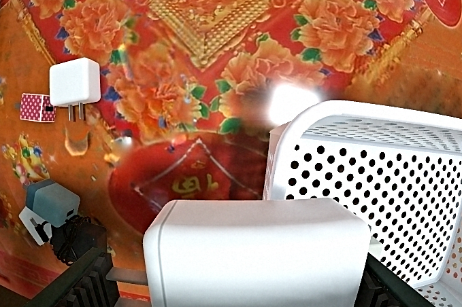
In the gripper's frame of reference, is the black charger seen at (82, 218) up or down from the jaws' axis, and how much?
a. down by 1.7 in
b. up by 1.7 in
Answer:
a
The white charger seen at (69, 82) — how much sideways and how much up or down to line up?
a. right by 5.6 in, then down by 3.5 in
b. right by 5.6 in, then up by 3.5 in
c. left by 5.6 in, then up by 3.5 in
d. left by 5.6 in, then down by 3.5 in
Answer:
c
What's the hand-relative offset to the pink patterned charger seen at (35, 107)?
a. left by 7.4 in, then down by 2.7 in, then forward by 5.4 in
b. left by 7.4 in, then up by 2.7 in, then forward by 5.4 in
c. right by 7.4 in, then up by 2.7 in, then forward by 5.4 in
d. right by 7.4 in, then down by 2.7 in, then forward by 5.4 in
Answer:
b
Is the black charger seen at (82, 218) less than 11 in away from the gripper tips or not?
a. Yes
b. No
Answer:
a
